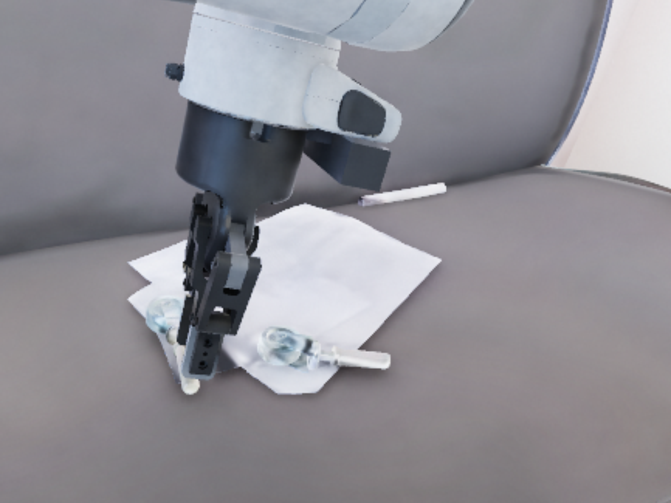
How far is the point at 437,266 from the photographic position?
30.44 inches

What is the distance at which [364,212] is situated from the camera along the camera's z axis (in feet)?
2.910

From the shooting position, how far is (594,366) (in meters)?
0.656

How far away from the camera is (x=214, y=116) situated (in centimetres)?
36.0

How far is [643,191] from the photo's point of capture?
942mm

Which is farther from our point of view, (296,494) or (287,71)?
(296,494)

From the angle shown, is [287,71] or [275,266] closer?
[287,71]

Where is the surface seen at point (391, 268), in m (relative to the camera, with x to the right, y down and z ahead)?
(0.061, 0.019, 0.732)

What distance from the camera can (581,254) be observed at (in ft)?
2.709

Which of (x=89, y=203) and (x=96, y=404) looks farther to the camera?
(x=89, y=203)

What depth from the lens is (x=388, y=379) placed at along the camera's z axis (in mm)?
590

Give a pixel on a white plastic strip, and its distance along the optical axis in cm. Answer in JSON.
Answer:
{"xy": [440, 186], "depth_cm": 98.4}

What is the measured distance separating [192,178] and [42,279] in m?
0.357

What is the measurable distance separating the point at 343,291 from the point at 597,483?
28.5 cm

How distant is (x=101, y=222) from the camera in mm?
751

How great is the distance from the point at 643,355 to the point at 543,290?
0.407 feet

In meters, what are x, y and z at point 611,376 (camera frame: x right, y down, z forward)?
(0.263, 0.120, 0.646)

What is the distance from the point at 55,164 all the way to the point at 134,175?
0.294 ft
